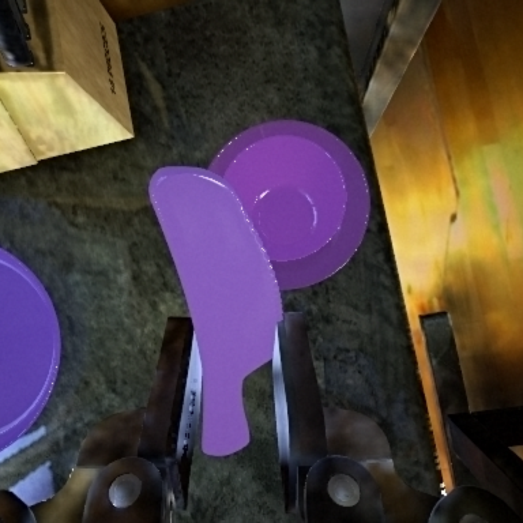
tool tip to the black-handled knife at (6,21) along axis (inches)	5.8
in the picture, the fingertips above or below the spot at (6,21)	below
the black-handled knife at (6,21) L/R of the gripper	left
